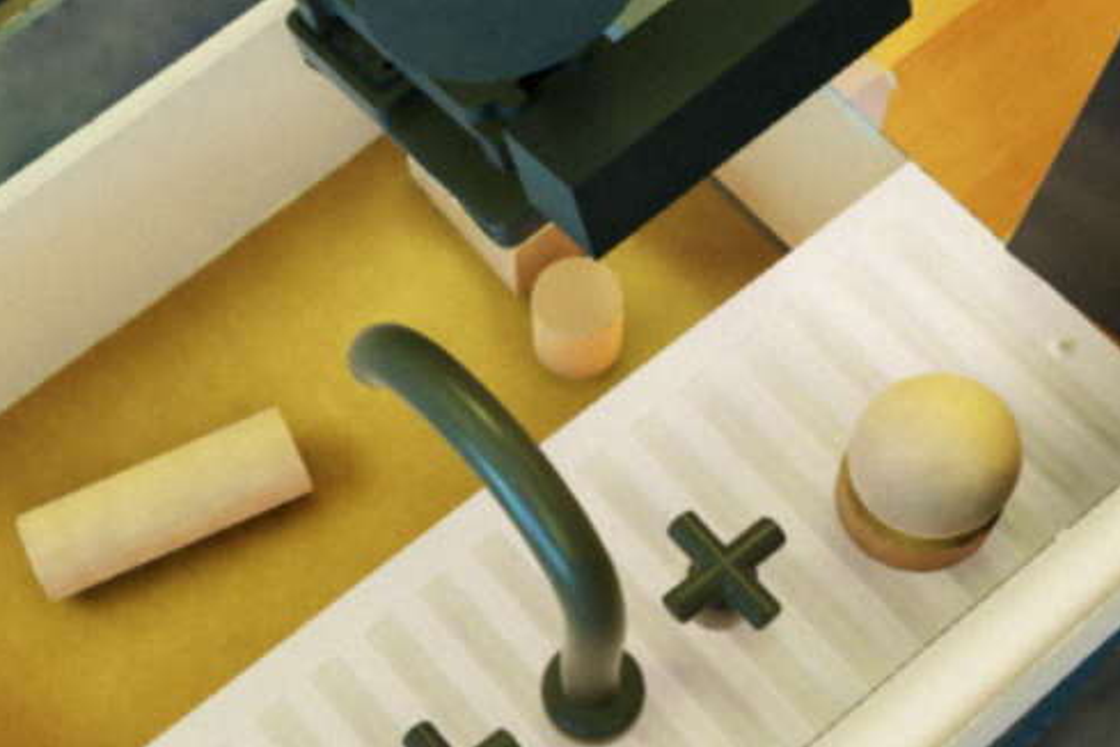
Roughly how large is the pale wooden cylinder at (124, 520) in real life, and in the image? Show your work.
True span ≈ 8.9 cm
Edges: (29, 561), (295, 448)
Span in the image = √((295 - 29)² + (561 - 448)²) = 289 px
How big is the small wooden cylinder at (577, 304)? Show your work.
True span ≈ 4.0 cm
Edges: (577, 257), (577, 377)
Span in the image = 377 - 257 = 120 px
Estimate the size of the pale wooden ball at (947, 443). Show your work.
True span ≈ 4.0 cm
Edges: (875, 516), (996, 395)
Span in the image = √((996 - 875)² + (516 - 395)²) = 171 px
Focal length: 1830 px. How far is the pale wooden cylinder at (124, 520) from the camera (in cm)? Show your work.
Distance from the camera = focal length × true span / span in the image = 1830 × 8.9 / 289 = 56.4 cm
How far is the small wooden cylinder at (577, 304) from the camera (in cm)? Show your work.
Distance from the camera = focal length × true span / span in the image = 1830 × 4.0 / 120 = 61.0 cm
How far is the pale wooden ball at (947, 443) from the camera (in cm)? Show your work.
Distance from the camera = focal length × true span / span in the image = 1830 × 4.0 / 171 = 42.8 cm
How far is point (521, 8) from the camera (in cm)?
35.4
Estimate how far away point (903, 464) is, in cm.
43.3
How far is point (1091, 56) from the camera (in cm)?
51.9
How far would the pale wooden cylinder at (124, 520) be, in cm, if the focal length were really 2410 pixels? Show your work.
Distance from the camera = focal length × true span / span in the image = 2410 × 8.9 / 289 = 74.2 cm
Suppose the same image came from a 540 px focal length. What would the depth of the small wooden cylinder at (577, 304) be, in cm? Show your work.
Distance from the camera = focal length × true span / span in the image = 540 × 4.0 / 120 = 18.0 cm
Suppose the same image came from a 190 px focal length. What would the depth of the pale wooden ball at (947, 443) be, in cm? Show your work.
Distance from the camera = focal length × true span / span in the image = 190 × 4.0 / 171 = 4.4 cm
